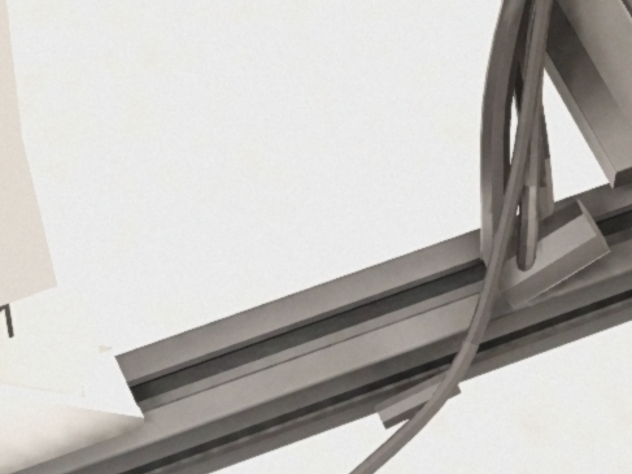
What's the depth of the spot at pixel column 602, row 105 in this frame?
59.7 cm.
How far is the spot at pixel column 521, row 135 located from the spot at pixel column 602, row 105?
3.3 cm.
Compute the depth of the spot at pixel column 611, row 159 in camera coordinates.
59.1 cm.
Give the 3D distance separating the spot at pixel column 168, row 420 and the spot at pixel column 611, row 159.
9.7 cm.
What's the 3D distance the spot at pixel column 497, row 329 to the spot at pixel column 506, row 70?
4.8 cm.
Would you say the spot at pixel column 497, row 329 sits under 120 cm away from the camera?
Yes.
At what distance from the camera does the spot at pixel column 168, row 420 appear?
56.8 cm.
